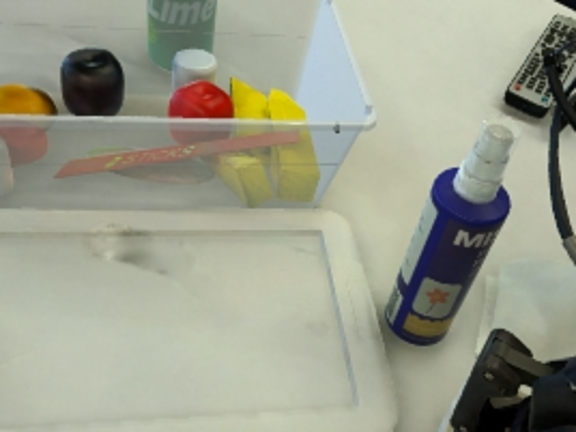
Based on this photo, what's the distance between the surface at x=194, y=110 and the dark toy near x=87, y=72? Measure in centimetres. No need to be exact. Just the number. 10
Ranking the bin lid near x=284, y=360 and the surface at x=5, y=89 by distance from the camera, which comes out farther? surface at x=5, y=89
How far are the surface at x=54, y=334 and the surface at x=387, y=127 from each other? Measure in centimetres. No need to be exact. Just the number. 37
